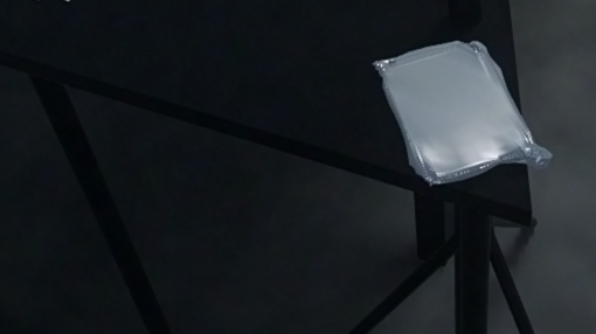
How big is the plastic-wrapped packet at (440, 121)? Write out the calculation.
Real size ≈ 8.3 cm
Edges: (403, 135), (510, 96)
Apparent size = √((510 − 403)² + (135 − 96)²) = 114 px
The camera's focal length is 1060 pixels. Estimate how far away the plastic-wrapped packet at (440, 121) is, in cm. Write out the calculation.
Distance = focal length × real size ÷ apparent size = 1060 × 8.3 ÷ 114 = 77.2 cm
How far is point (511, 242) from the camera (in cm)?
141.4
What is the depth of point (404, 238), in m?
1.42
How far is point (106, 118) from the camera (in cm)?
157.4
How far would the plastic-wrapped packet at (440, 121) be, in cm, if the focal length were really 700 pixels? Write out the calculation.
Distance = focal length × real size ÷ apparent size = 700 × 8.3 ÷ 114 = 51.0 cm
